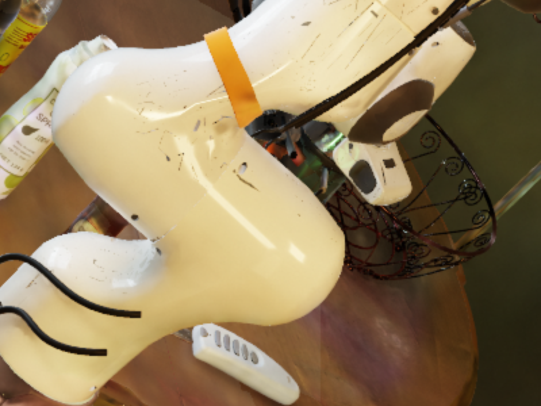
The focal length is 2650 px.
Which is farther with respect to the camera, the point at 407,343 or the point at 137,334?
the point at 407,343

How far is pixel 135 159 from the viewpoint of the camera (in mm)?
1945

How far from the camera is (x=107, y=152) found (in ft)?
6.393

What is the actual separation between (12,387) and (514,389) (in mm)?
2236

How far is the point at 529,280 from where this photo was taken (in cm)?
413.4

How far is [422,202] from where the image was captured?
3342 millimetres

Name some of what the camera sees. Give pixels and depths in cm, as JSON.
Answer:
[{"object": "floor lamp", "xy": [528, 179], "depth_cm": 347.0}, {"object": "wire basket", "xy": [396, 219], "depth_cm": 295.7}, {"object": "white remote", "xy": [242, 367], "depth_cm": 268.2}]

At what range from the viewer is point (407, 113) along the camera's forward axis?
2.407m

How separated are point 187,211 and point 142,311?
0.300ft

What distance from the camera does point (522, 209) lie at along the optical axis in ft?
13.508

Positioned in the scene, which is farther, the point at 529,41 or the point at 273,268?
the point at 529,41

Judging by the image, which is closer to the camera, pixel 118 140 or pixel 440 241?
pixel 118 140

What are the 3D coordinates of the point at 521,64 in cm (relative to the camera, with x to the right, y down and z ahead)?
(38.7, -21.4, 407.5)

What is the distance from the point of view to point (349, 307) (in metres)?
2.994

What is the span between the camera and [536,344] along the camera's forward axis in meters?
4.149

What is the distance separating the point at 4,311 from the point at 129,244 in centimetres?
11.8

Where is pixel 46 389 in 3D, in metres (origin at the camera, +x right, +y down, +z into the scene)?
(-0.172, 0.143, 2.036)

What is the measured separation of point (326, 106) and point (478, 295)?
2.250m
